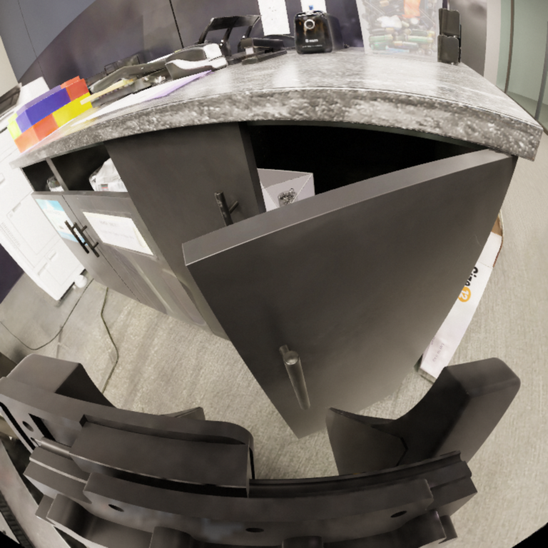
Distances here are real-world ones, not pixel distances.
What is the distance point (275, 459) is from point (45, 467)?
88.8 centimetres

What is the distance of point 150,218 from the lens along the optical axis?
54.2 cm

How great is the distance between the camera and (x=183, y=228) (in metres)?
0.518

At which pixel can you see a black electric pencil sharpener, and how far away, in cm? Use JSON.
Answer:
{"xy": [309, 26], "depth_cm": 41.2}

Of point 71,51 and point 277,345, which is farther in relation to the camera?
point 71,51

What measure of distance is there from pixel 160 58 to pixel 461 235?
1.084m

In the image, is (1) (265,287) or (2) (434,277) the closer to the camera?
(1) (265,287)

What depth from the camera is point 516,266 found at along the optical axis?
1.007 metres

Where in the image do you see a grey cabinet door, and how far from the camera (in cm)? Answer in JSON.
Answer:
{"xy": [104, 271], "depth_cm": 103.2}

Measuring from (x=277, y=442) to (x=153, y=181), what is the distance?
0.801m

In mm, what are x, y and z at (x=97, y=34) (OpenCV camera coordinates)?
(-807, -1093, 746)

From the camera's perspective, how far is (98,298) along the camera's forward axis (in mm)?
1319

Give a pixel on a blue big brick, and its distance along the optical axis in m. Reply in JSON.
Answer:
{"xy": [52, 98], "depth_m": 0.598}

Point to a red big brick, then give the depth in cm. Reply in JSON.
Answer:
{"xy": [74, 86], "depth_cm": 66.5}

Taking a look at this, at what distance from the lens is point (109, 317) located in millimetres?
1219

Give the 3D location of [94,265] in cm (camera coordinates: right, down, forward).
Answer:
(-78.3, -3.9, 104.1)

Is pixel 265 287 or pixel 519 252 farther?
pixel 519 252

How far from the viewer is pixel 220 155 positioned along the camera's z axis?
1.134 feet

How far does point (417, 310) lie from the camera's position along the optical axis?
12.22 inches

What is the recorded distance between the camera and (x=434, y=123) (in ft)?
0.639

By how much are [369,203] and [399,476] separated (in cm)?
14.9
